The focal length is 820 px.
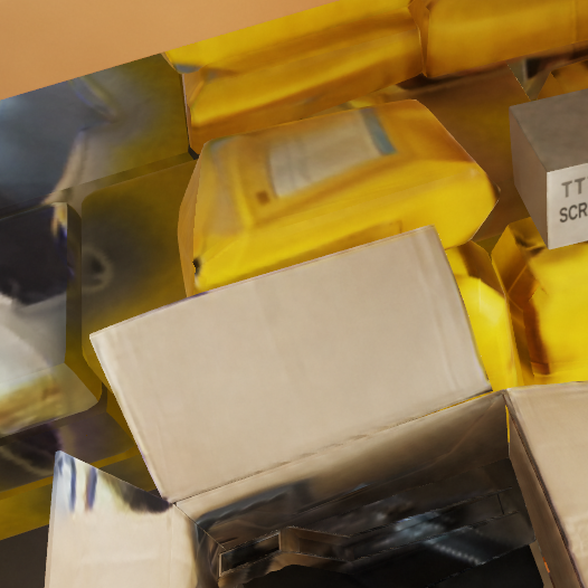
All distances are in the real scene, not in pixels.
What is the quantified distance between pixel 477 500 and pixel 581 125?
1.150 ft

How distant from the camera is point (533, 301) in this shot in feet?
2.55

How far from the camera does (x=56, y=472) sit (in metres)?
0.62

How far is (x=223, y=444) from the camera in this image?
755 mm

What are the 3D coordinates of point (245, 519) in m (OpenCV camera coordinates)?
(-0.044, 0.215, 0.824)

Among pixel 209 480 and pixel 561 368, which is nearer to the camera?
pixel 209 480

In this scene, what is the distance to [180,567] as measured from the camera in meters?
0.75

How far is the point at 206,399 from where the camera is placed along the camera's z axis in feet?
2.44

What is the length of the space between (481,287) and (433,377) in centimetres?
10.1

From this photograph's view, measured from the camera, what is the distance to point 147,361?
2.417 feet

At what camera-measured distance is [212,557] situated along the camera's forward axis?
32.91 inches

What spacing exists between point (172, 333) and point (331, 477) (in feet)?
0.68

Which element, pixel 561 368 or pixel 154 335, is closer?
pixel 154 335

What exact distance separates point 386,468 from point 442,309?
18.6cm

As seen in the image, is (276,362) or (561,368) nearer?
(276,362)

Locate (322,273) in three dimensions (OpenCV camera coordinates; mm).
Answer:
(25, -18, 712)

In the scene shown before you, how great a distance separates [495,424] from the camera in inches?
31.16

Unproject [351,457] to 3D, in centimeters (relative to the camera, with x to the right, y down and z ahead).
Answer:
(5.4, 15.0, 76.9)

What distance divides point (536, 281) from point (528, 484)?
201mm

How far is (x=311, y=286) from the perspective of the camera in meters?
0.72

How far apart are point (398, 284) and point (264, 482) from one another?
0.22 meters
